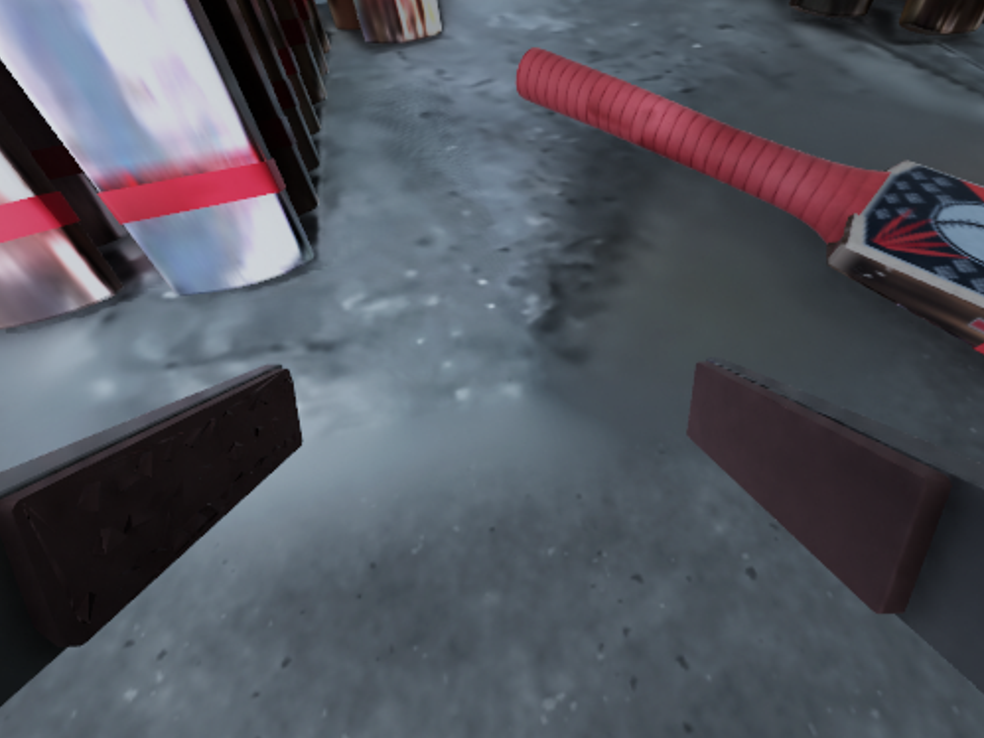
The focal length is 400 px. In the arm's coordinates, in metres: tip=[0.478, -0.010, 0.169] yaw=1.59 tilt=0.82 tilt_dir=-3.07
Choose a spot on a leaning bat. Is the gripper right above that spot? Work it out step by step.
Leaning bat: at (140, 107)
Spot straight below the gripper: (518, 521)
Gap right in the picture: about -0.220 m
Gap up in the picture: about 0.230 m
Picture right, in the arm's axes = (cos(yaw), sin(yaw)) = (cos(1.59), sin(1.59)) = (-0.019, 1.000)
Picture up, in the arm's axes = (-sin(yaw), cos(yaw)) = (-1.000, -0.019)
Move = gap right * picture right + gap up * picture up = -0.220 * (-0.019, 1.000) + 0.230 * (-1.000, -0.019) = (-0.226, -0.224) m
Target = tip + move = (0.478, -0.010) + (-0.226, -0.224) = (0.252, -0.234) m
Length of the move = sqrt((-0.226)^2 + (-0.224)^2) = 0.318 m
Lined up (within 0.02 m)? 0.318 >= 0.02, so no
